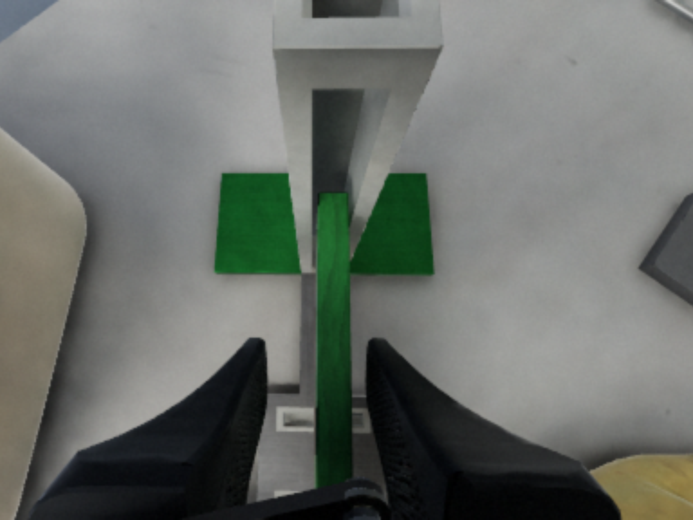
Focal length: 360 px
1. the plank seen at column 340, row 407 or the spot at pixel column 656, row 414 nearer to camera
Options: the spot at pixel column 656, row 414 | the plank seen at column 340, row 407
the plank seen at column 340, row 407
2. How much depth separates the spot at pixel column 258, row 394 from the spot at pixel column 475, row 347?
Options: 2 inches | 1 inch | 4 inches
4 inches
3. How far into the scene is the spot at pixel column 110, row 481, counting from the camera?
Options: 4 inches | 2 inches | 7 inches | 3 inches
2 inches
4. Which sits in front relative to the camera, the spot at pixel column 100, row 347 or the spot at pixel column 83, row 2?
Options: the spot at pixel column 83, row 2 | the spot at pixel column 100, row 347
the spot at pixel column 100, row 347
5. At what distance from the camera does the spot at pixel column 103, row 260 appear?
Options: 6 inches | 8 inches
8 inches
6. Estimate the true distance between the spot at pixel column 110, row 481 and the spot at pixel column 656, row 414.
Options: 5 inches | 11 inches | 7 inches
11 inches
